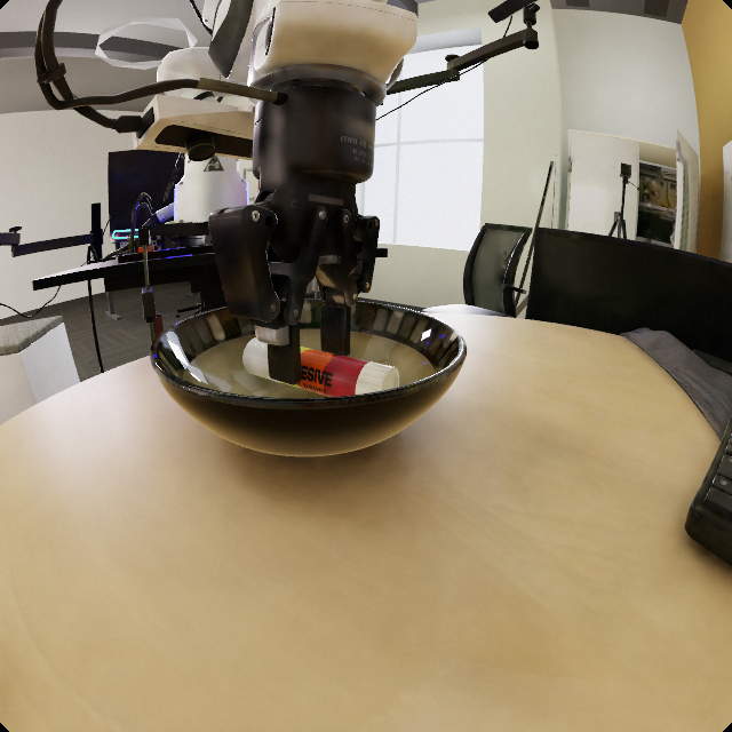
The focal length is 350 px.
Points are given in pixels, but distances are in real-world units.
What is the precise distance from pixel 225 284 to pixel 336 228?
7.9 centimetres

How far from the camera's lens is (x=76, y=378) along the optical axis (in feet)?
4.346

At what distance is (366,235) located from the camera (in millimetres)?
242

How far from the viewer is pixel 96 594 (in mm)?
88

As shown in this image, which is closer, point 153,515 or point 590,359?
point 153,515

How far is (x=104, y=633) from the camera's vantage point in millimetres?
74

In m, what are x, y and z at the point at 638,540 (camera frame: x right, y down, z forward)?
(0.135, 0.086, 0.122)

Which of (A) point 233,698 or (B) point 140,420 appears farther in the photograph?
(B) point 140,420

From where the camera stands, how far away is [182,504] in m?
0.146

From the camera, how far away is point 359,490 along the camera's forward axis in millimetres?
169

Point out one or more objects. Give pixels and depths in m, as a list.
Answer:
- grey cloth [718, 411]: 0.237 m

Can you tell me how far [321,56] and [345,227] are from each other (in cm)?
10.6

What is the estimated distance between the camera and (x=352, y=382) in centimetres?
20.8

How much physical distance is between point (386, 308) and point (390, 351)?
1.62 inches

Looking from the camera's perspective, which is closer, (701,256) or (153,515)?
(153,515)

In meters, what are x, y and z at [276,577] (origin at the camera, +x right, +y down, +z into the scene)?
(-0.035, 0.081, 0.116)

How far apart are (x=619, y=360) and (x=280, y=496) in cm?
44.9

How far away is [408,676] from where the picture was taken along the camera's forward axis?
0.080 m
